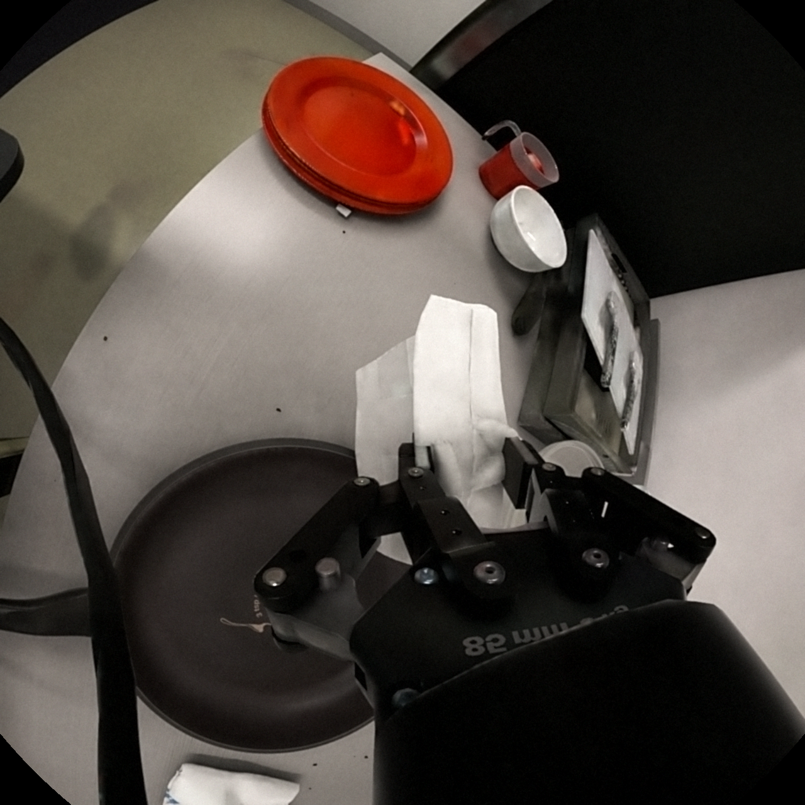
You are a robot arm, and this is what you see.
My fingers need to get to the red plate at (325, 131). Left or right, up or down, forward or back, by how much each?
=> Move 109 millimeters to the left, 266 millimeters up and 256 millimeters forward.
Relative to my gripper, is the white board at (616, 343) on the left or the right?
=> right
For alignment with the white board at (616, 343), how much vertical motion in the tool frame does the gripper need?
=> Nudge it 15 millimeters up.
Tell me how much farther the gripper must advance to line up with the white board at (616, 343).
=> Something like 279 millimeters.
